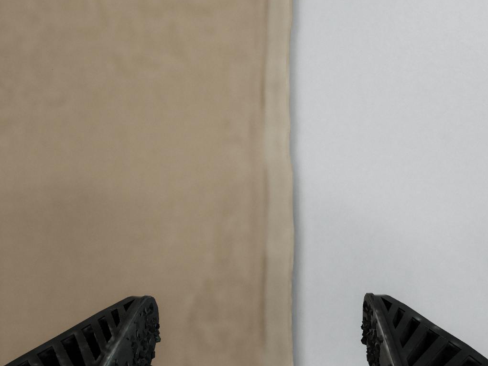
how far forward must the claw go to be level with the spot at (65, 318)
Use millimeters.
28 mm from the fingertips.
Quick one: is the spot at (65, 318) leftward of the tool tip? Answer yes or no.
yes
If I wanted my jaws lined up with the spot at (26, 280), how far would I slide sideways? Use millimeters.
It comes to 73 mm left.
How far apart are the fingertips and the spot at (257, 300)? Use millimeters.
About 50 mm from the spot at (257, 300).
How far forward until the jaws are level with the spot at (26, 280)? Use millimeters.
The spot at (26, 280) is 37 mm ahead.
